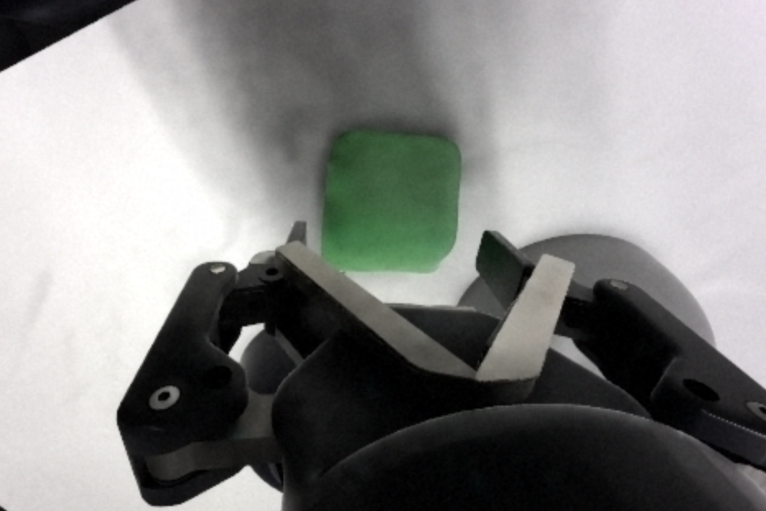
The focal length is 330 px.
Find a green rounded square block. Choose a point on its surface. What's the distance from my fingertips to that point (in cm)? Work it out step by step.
Where the fingertips would meet: pixel (392, 231), depth ≈ 17.3 cm
Green rounded square block: pixel (363, 228), depth ≈ 17.6 cm
Ahead = object depth − fingertip depth = 17.6 − 17.3 = 0.3 cm
Right of the fingertips ≈ -1.5 cm
Down from the fingertips ≈ -0.2 cm
Straight-line distance = √(ahead² + right² + down²) = √(0.3² + (-1.5)² + (-0.2)²) = 1.5 cm
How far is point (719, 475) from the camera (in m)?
0.035
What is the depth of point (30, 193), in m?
0.228
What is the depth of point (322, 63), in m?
0.190
